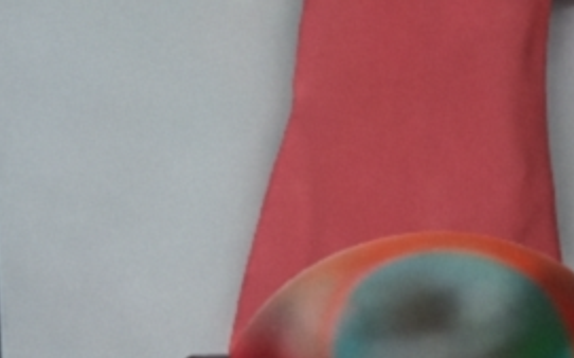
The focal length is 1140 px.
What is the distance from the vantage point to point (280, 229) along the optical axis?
0.31 m

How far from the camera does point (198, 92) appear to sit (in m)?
0.32

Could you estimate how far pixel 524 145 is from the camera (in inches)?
12.42

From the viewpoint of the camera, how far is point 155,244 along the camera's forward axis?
1.018ft

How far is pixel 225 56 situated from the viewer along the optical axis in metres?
0.32

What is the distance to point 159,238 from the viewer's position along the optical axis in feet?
1.02

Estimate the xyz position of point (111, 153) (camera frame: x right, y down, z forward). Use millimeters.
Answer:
(-49, -7, 312)

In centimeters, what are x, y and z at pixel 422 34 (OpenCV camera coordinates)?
(3.8, -4.0, 32.4)

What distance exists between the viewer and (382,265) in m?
0.15

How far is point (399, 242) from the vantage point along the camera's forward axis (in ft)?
0.52

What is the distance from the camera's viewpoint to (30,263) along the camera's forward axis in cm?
30.2

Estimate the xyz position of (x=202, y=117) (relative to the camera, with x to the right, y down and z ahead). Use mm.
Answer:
(-24, -17, 320)
